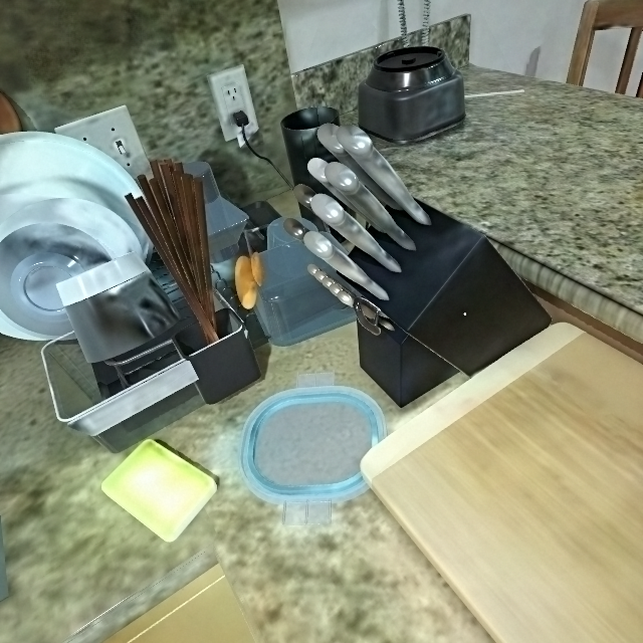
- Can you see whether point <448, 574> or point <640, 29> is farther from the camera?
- Point <640, 29>.
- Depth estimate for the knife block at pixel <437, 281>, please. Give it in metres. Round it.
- ~0.45 metres.
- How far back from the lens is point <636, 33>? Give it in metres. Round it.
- ~1.11 metres.
